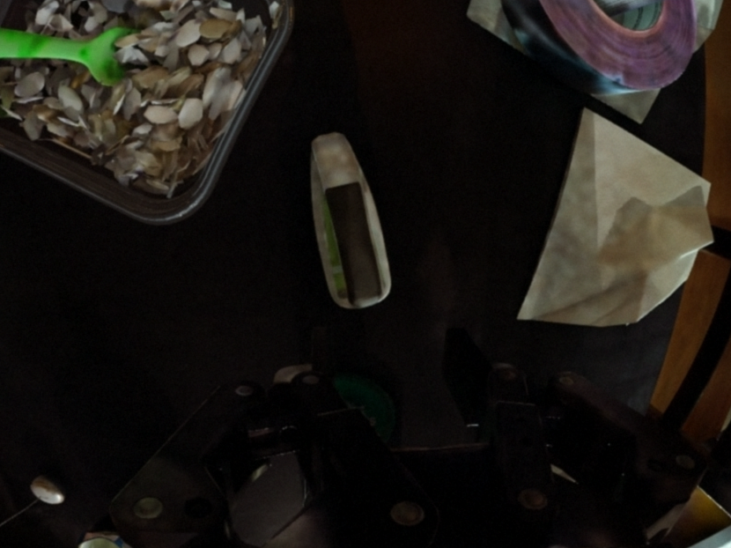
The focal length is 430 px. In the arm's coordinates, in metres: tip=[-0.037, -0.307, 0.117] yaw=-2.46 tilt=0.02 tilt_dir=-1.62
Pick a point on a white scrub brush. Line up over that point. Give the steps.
White scrub brush: pixel (356, 279)
Spot straight below the gripper: (369, 300)
Error right in the picture ≈ -0.008 m
Error up in the picture ≈ 0.012 m
Picture right, in the arm's axes = (cos(yaw), sin(yaw)) = (cos(-2.46), sin(-2.46)) = (-0.777, -0.630)
Picture up, in the arm's axes = (-sin(yaw), cos(yaw)) = (0.630, -0.777)
Move = error right · picture right + error up · picture up = -0.008 · (-0.777, -0.630) + 0.012 · (0.630, -0.777) = (0.014, -0.004) m
New position = tip + move = (-0.037, -0.307) + (0.014, -0.004) = (-0.023, -0.311) m
Length of the move = √(0.014² + (-0.004)²) = 0.015 m
Lined up before the move (within 0.02 m)? 0.015 < 0.02, so yes
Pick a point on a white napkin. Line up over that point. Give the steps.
White napkin: pixel (625, 214)
Spot straight below the gripper: (369, 300)
Error right in the picture ≈ 0.206 m
Error up in the picture ≈ 0.047 m
Picture right, in the arm's axes = (cos(yaw), sin(yaw)) = (cos(-2.46), sin(-2.46)) = (-0.777, -0.630)
Picture up, in the arm's axes = (-sin(yaw), cos(yaw)) = (0.630, -0.777)
Move = error right · picture right + error up · picture up = 0.206 · (-0.777, -0.630) + 0.047 · (0.630, -0.777) = (-0.130, -0.166) m
New position = tip + move = (-0.037, -0.307) + (-0.130, -0.166) = (-0.167, -0.473) m
Length of the move = √((-0.130)² + (-0.166)²) = 0.211 m
Lined up before the move (within 0.02 m)? 0.211 ≥ 0.02, so no
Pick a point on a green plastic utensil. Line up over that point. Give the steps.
Green plastic utensil: pixel (18, 43)
Spot straight below the gripper: (369, 300)
Error right in the picture ≈ -0.200 m
Error up in the picture ≈ 0.148 m
Picture right, in the arm's axes = (cos(yaw), sin(yaw)) = (cos(-2.46), sin(-2.46)) = (-0.777, -0.630)
Picture up, in the arm's axes = (-sin(yaw), cos(yaw)) = (0.630, -0.777)
Move = error right · picture right + error up · picture up = -0.200 · (-0.777, -0.630) + 0.148 · (0.630, -0.777) = (0.249, 0.011) m
New position = tip + move = (-0.037, -0.307) + (0.249, 0.011) = (0.212, -0.296) m
Length of the move = √(0.249² + 0.011²) = 0.249 m
Lined up before the move (within 0.02 m)? 0.249 ≥ 0.02, so no
